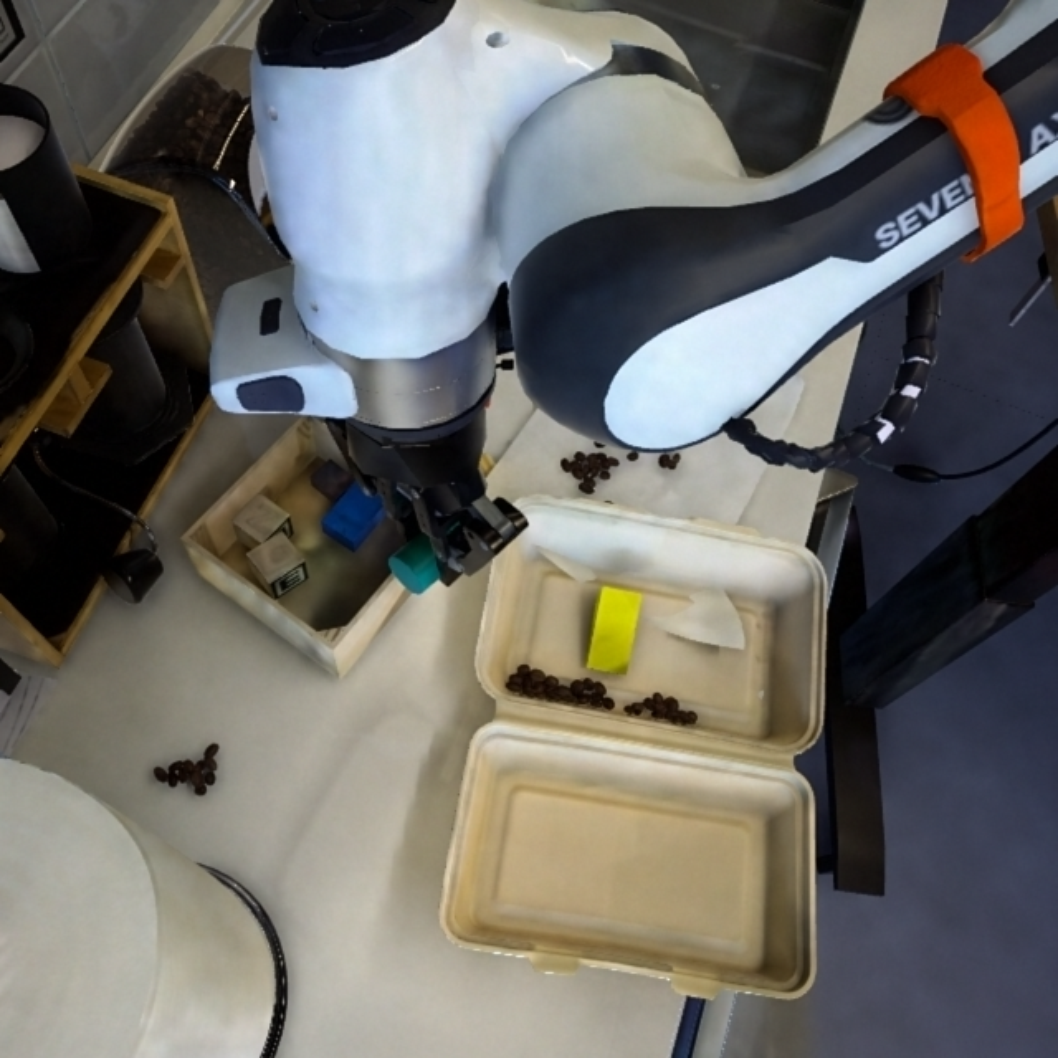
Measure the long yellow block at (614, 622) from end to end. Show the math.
Physical size ≈ 5.9 cm
Edge pixels: (605, 670), (621, 588)
Size in pixels = √((621 - 605)² + (670 - 588)²) = 84 px
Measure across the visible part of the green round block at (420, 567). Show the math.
Physical size ≈ 2.9 cm
Edge pixels: (403, 545), (433, 583)
Size in pixels = √((433 - 403)² + (583 - 545)²) = 48 px
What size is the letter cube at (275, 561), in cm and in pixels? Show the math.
Physical size ≈ 4.0 cm
Edge pixels: (263, 542), (293, 588)
Size in pixels = √((293 - 263)² + (588 - 542)²) = 55 px
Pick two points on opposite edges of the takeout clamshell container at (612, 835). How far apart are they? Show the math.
Physical size ≈ 30.6 cm
Edge pixels: (622, 971), (687, 517)
Size in pixels = √((687 - 622)² + (971 - 517)²) = 459 px
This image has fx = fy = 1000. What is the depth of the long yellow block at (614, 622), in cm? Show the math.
Depth = focal length · physical size / size in pixels = 1000 · 5.9 / 84 = 70.2 cm
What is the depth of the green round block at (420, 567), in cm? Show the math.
Depth = focal length · physical size / size in pixels = 1000 · 2.9 / 48 = 60.4 cm
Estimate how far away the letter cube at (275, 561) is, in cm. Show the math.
Depth = focal length · physical size / size in pixels = 1000 · 4.0 / 55 = 72.7 cm
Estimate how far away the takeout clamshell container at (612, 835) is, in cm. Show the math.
Depth = focal length · physical size / size in pixels = 1000 · 30.6 / 459 = 66.7 cm
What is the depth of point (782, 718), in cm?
70.1
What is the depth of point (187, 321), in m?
0.719
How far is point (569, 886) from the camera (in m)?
0.627
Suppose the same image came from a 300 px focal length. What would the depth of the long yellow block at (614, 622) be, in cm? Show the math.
Depth = focal length · physical size / size in pixels = 300 · 5.9 / 84 = 21.1 cm
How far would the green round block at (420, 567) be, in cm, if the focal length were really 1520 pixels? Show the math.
Depth = focal length · physical size / size in pixels = 1520 · 2.9 / 48 = 91.8 cm
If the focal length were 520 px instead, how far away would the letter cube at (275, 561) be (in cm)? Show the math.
Depth = focal length · physical size / size in pixels = 520 · 4.0 / 55 = 37.8 cm
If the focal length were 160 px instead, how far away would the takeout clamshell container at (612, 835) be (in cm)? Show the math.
Depth = focal length · physical size / size in pixels = 160 · 30.6 / 459 = 10.7 cm
